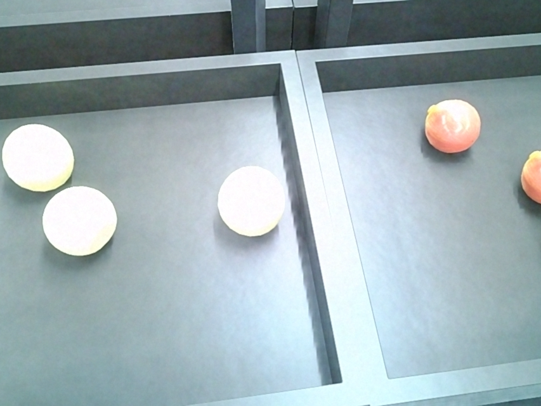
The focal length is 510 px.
camera range to the round white fruit @ (252, 189) = 61.5cm.
the spot at pixel (78, 340) camera range = 60.3cm.
3D distance between the round white fruit @ (252, 189) and the spot at pixel (310, 7) = 36.4cm.
the spot at pixel (237, 375) depth value = 58.3cm.
depth of the spot at pixel (313, 332) = 60.9cm.
